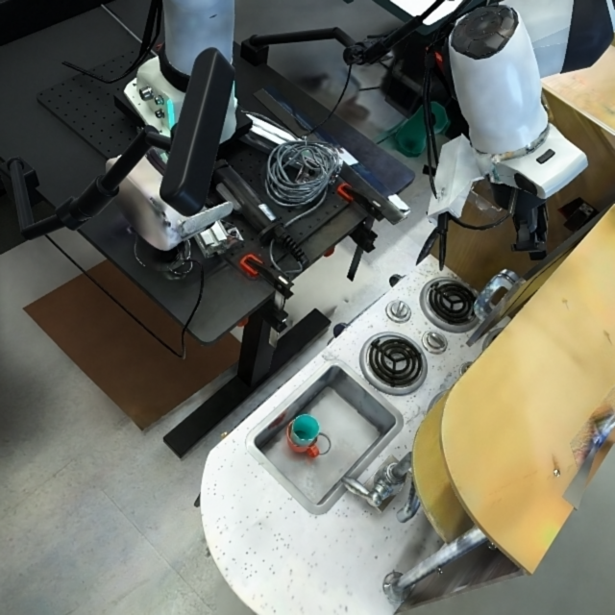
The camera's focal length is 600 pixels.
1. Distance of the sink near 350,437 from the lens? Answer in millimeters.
1142
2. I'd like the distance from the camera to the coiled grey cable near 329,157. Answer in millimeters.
1147
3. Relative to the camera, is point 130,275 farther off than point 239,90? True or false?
false
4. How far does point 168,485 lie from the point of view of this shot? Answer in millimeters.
1516
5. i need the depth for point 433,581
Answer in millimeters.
858
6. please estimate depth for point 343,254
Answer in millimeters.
2013
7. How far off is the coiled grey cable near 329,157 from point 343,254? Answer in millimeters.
876
